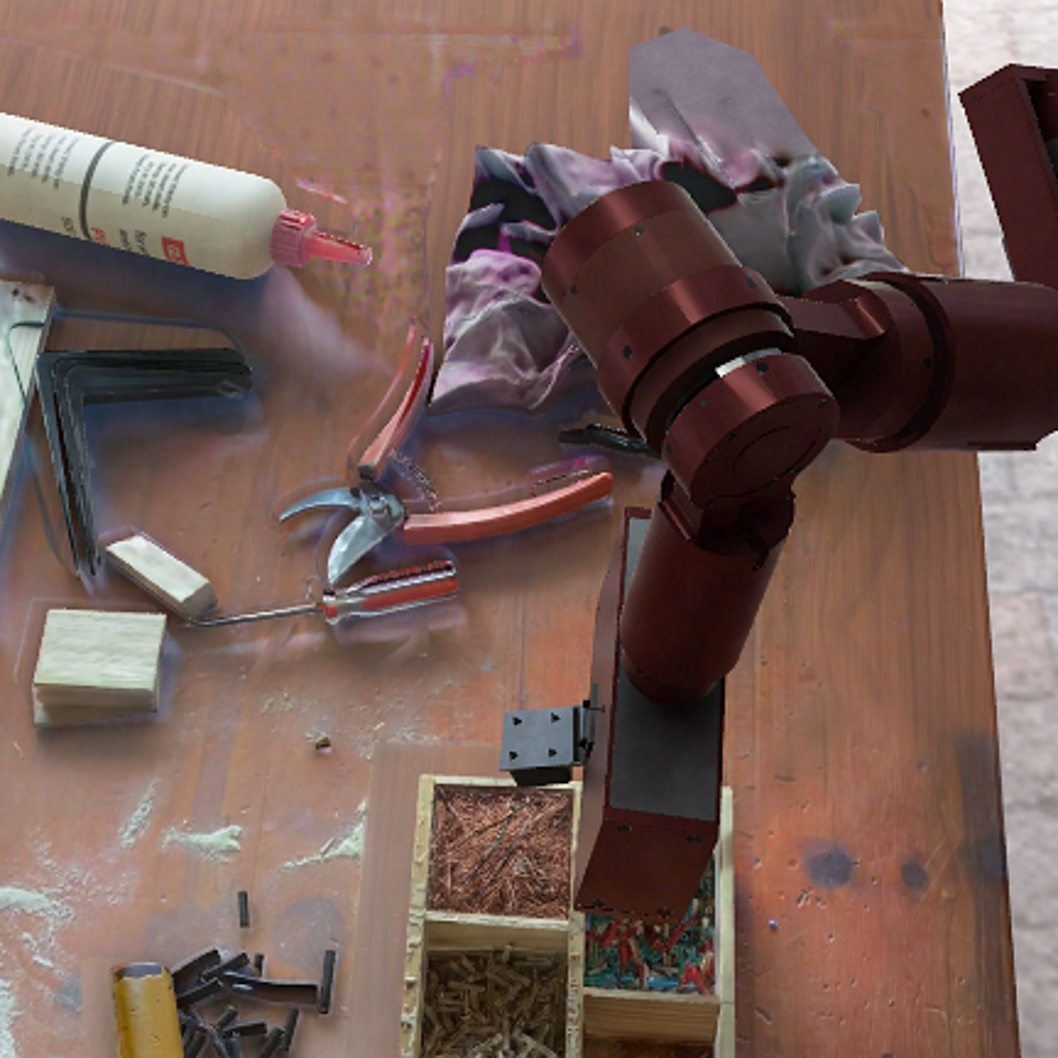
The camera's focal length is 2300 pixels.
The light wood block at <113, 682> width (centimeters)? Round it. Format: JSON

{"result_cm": 6}

